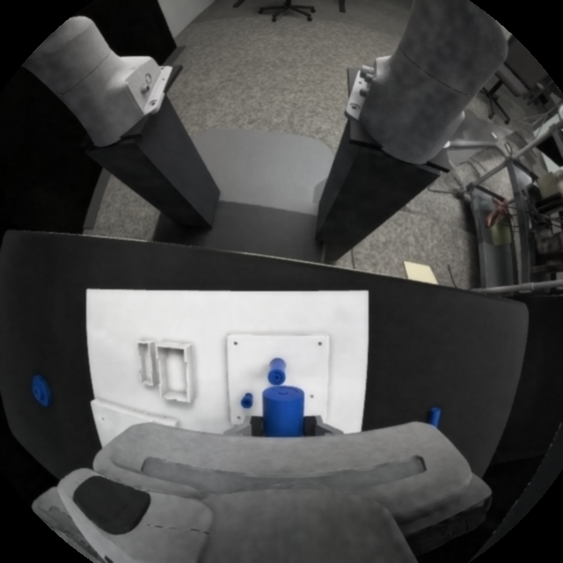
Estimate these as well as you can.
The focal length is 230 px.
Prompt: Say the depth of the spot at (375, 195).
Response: 40.0 centimeters.

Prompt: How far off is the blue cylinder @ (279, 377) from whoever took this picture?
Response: 19.8 centimeters.

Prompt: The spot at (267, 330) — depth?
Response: 25.1 centimeters.

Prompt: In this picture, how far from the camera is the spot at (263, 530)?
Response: 3.3 centimeters.

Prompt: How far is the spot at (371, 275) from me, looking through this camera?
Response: 26.3 centimeters.

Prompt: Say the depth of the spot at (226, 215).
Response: 78.7 centimeters.

